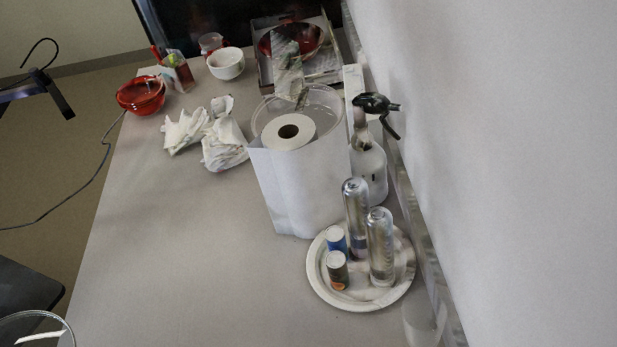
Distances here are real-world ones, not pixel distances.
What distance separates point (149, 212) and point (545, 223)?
3.295 feet

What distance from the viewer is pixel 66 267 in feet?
7.472

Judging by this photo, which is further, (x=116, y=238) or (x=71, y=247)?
(x=71, y=247)

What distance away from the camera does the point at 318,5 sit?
1574mm

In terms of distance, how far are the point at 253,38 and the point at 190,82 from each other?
261 mm

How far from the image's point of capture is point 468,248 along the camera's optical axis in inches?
23.95

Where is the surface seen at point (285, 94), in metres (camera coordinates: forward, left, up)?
(1.283, 0.066, 0.228)

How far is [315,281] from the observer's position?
0.925 metres

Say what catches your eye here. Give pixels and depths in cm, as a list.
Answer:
- mottled rectangular slab (283, 79): 131.5 cm
- white paper towel roll (303, 170): 86.4 cm
- red bowl (136, 94): 150.0 cm
- rectangular container (177, 75): 146.2 cm
- crumpled white cloth (188, 124): 131.7 cm
- clear glass (420, 327): 83.4 cm

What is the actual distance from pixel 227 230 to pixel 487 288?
2.189 ft

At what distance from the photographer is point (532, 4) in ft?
1.062

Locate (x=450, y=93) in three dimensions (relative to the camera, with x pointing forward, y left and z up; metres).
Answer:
(0.560, -0.178, 0.101)

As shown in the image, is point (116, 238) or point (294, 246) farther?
point (116, 238)

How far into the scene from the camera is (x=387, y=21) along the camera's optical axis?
87.7 centimetres

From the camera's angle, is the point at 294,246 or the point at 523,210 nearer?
the point at 523,210

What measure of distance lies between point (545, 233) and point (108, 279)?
3.151ft

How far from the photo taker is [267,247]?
3.361ft

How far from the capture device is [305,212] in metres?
0.952
